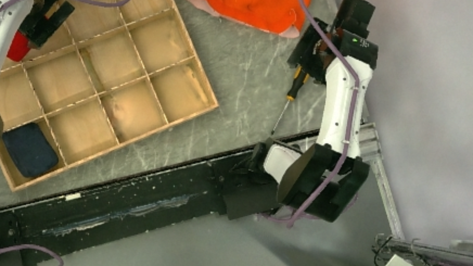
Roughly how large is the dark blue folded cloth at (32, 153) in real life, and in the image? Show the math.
Physical size ≈ 10.1 cm
Edges: (17, 127), (43, 172)
Apparent size = √((43 - 17)² + (172 - 127)²) = 52 px
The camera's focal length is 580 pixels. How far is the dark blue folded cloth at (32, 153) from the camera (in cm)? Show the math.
Distance = focal length × physical size / apparent size = 580 × 10.1 / 52 = 112.7 cm
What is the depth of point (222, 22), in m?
1.275
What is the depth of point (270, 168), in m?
1.082
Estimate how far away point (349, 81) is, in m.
0.898
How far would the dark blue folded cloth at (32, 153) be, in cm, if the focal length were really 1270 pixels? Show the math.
Distance = focal length × physical size / apparent size = 1270 × 10.1 / 52 = 246.7 cm
